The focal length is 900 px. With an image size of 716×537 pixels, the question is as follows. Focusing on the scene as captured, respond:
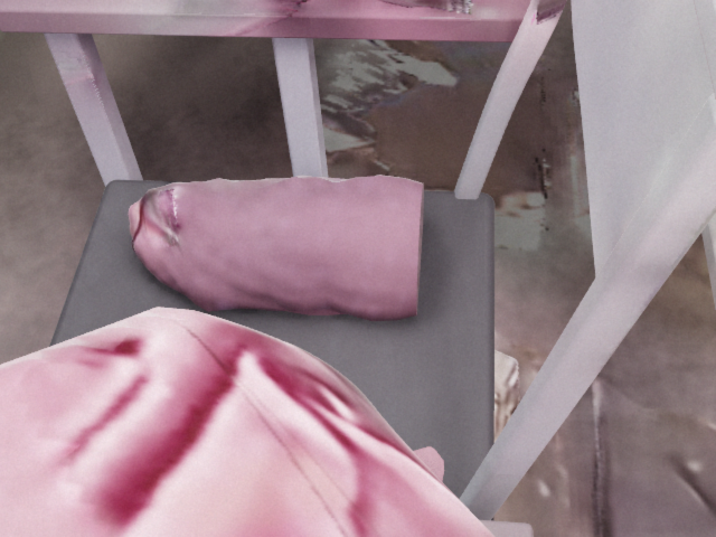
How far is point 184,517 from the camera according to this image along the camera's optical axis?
0.270m

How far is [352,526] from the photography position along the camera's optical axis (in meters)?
0.289

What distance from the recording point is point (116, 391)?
292 millimetres

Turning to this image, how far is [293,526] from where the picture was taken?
0.281m

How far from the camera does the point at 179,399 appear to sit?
0.299m

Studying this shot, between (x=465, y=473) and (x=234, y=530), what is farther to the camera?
(x=465, y=473)

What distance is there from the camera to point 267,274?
0.732 m

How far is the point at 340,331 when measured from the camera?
0.757 meters

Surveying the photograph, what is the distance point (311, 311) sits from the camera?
76.3cm

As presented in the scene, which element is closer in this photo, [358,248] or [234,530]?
[234,530]

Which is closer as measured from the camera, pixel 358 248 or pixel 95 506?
pixel 95 506

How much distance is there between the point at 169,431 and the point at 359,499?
6.7cm

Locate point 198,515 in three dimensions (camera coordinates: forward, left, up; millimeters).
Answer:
(272, 48, -75)

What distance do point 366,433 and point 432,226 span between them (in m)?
0.507

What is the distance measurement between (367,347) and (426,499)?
17.08 inches

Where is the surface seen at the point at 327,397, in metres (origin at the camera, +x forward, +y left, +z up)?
(0.334, 0.011, -0.048)

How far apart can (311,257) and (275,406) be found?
1.331ft

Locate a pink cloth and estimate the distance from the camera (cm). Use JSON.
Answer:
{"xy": [218, 247], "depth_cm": 73.7}
